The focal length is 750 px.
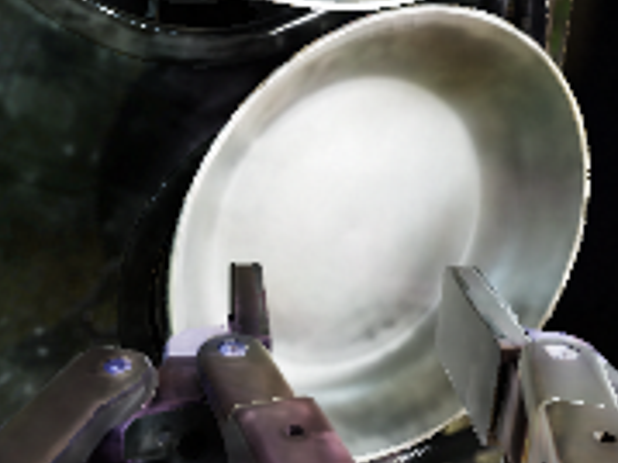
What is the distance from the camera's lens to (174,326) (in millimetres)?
293

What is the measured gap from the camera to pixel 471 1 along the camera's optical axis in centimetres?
37.8

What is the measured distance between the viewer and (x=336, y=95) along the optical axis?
334mm

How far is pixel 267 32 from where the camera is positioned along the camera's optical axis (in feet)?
1.067

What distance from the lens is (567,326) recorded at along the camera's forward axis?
19.51 inches

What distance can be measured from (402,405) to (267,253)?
0.114m

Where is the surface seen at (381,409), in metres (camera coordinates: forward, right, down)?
(0.393, 0.035, 0.091)

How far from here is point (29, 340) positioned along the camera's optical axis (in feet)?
1.050

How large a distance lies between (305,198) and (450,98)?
83mm

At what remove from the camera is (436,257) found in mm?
398

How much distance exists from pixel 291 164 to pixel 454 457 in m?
0.243

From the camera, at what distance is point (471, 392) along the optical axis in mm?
152

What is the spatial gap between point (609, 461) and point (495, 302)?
5.9 centimetres

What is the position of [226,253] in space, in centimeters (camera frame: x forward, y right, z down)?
(33.5, -3.8, 1.0)

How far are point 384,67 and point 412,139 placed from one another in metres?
0.041

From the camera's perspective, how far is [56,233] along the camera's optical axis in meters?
0.310

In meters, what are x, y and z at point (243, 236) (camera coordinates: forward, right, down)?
(0.336, -0.030, 0.002)
